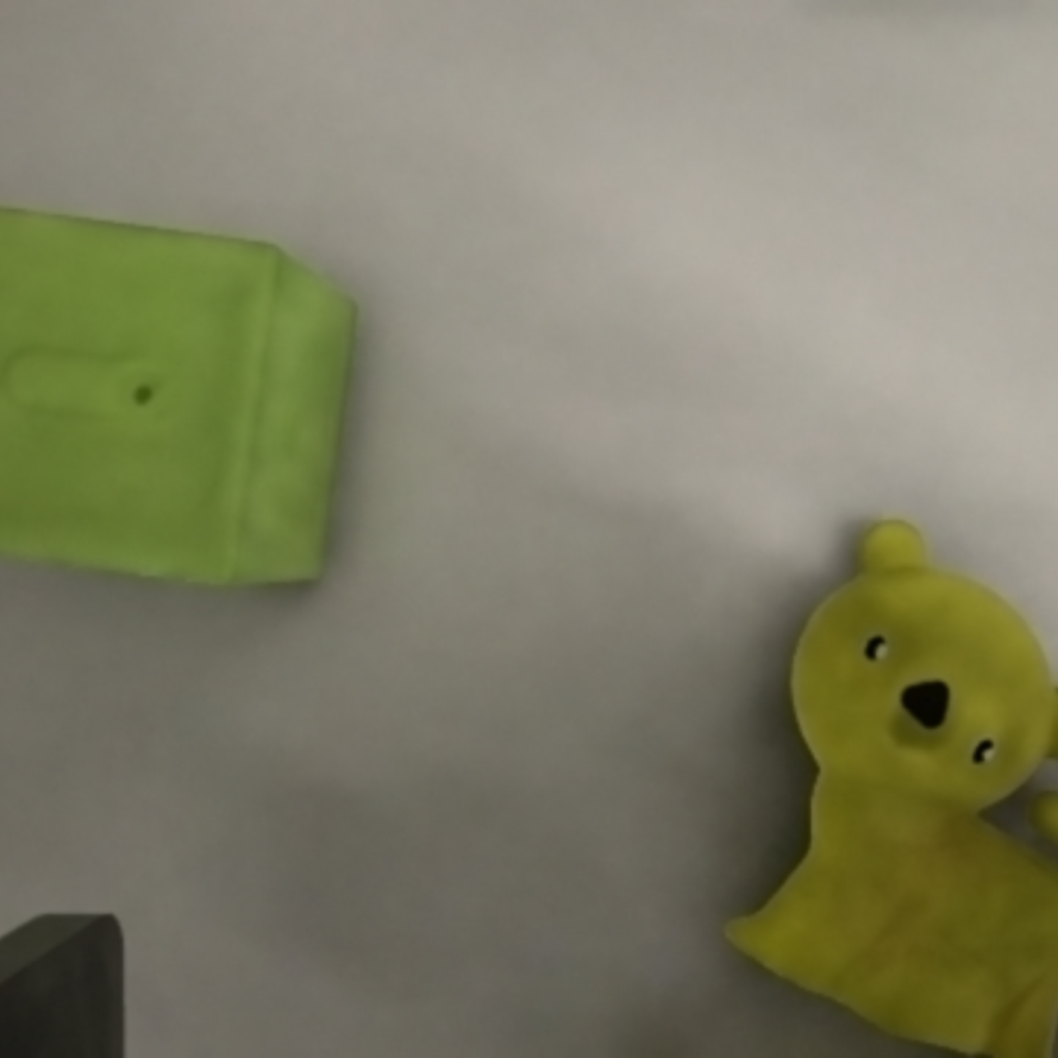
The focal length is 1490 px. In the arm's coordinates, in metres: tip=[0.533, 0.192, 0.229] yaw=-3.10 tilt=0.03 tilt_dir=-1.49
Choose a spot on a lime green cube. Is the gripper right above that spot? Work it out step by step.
Lime green cube: pixel (157, 442)
Going straight down, the gripper lands at: (694, 746)
Offset right in the image ≈ -0.084 m
Offset up in the image ≈ 0.056 m
Image right, in the arm's axes = (cos(yaw), sin(yaw)) = (cos(-3.10), sin(-3.10)) = (-0.999, -0.042)
Image up, in the arm's axes = (-sin(yaw), cos(yaw)) = (0.042, -0.999)
Move = offset right × image right + offset up × image up = -0.084 × (-0.999, -0.042) + 0.056 × (0.042, -0.999) = (0.086, -0.052) m
Target = tip + move = (0.533, 0.192) + (0.086, -0.052) = (0.619, 0.140) m
Distance to move = √(0.086² + (-0.052)²) = 0.100 m
Lined up (within 0.02 m)? 0.100 ≥ 0.02, so no
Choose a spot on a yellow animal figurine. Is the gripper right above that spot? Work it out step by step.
Yellow animal figurine: pixel (906, 909)
Going straight down, the gripper lands at: (694, 746)
Offset right in the image ≈ 0.036 m
Offset up in the image ≈ -0.024 m
Image right, in the arm's axes = (cos(yaw), sin(yaw)) = (cos(-3.10), sin(-3.10)) = (-0.999, -0.042)
Image up, in the arm's axes = (-sin(yaw), cos(yaw)) = (0.042, -0.999)
Move = offset right × image right + offset up × image up = 0.036 × (-0.999, -0.042) + (-0.024) × (0.042, -0.999) = (-0.037, 0.022) m
Target = tip + move = (0.533, 0.192) + (-0.037, 0.022) = (0.496, 0.214) m
Distance to move = √((-0.037)² + 0.022²) = 0.043 m
Lined up (within 0.02 m)? 0.043 ≥ 0.02, so no
